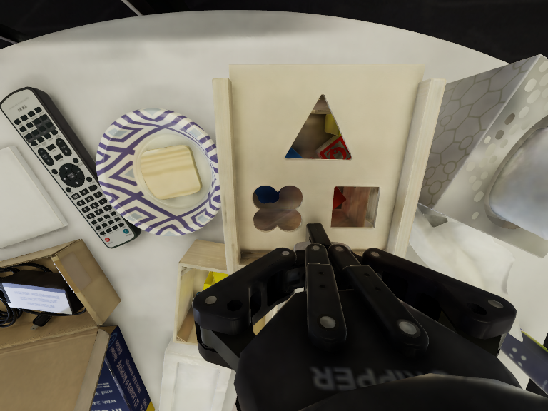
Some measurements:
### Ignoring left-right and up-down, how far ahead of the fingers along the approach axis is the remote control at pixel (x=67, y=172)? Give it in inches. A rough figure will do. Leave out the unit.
4

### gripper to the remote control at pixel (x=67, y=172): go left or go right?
left

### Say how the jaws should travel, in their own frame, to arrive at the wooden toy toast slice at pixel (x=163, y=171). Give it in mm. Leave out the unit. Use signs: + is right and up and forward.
-173, 29, 119

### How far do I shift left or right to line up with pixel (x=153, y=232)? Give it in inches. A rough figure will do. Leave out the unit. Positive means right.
-7

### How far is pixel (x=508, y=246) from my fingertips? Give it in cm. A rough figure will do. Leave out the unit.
35

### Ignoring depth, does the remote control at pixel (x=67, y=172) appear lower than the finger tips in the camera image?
no

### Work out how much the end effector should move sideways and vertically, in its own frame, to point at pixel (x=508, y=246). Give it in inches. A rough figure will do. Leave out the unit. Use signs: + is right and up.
13, -3

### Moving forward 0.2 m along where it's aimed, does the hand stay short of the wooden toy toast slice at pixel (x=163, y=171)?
no

